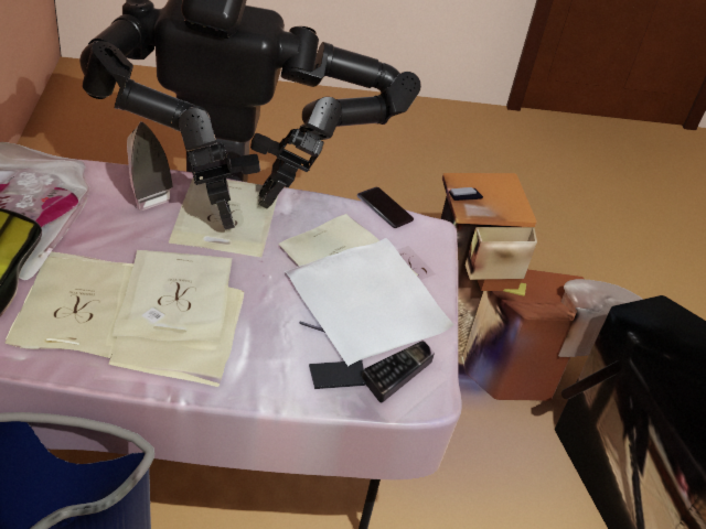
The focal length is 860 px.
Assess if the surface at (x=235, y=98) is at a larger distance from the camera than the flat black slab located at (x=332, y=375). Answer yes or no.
Yes.

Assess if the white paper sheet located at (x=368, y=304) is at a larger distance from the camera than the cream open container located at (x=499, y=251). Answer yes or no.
No.

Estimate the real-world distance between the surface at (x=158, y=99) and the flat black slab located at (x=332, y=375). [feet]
2.6 feet.

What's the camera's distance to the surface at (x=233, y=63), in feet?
7.7 feet.

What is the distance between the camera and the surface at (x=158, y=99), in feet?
7.0 feet.

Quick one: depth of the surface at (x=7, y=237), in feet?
7.1 feet.

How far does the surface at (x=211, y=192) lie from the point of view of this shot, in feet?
7.4 feet.

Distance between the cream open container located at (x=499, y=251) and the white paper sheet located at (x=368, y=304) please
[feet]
2.1 feet.

